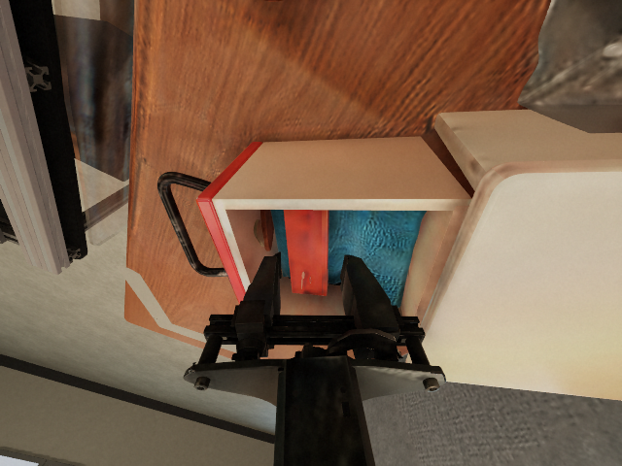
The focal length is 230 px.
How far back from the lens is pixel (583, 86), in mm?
around 133 millimetres
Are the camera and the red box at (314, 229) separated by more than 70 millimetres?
yep
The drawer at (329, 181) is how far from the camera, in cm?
around 11.6 centimetres
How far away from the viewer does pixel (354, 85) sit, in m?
around 0.148 metres
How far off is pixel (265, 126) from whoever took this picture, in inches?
around 6.7 inches
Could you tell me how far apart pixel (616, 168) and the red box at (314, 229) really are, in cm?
around 11.9 centimetres
